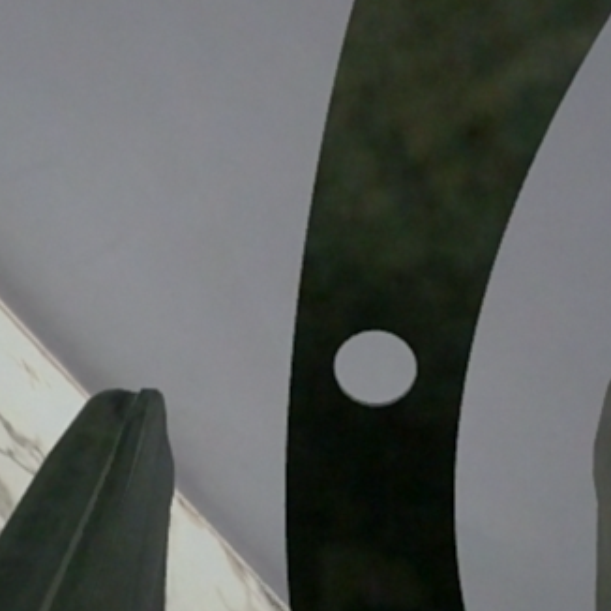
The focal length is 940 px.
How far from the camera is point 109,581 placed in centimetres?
8.3

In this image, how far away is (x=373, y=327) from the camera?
0.097 metres

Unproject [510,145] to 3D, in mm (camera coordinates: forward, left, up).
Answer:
(90, -20, 15)

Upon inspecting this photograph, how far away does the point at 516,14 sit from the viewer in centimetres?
8.6

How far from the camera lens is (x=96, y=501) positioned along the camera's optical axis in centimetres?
8.7

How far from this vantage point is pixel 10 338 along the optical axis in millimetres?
521

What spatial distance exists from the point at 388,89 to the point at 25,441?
42.8cm

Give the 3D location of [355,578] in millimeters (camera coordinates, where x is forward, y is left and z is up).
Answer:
(108, -6, -32)

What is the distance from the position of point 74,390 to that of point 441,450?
470 mm

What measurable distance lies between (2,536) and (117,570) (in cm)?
1.0

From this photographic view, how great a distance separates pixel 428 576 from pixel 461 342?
0.097ft

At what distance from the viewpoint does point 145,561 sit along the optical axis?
95 millimetres

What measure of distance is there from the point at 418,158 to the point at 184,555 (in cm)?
49.4

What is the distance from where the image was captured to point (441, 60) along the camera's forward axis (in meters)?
0.088

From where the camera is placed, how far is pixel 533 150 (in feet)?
0.294

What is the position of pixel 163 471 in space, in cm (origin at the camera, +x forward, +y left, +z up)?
(10.1, 1.5, -1.8)

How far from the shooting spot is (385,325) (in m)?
0.097
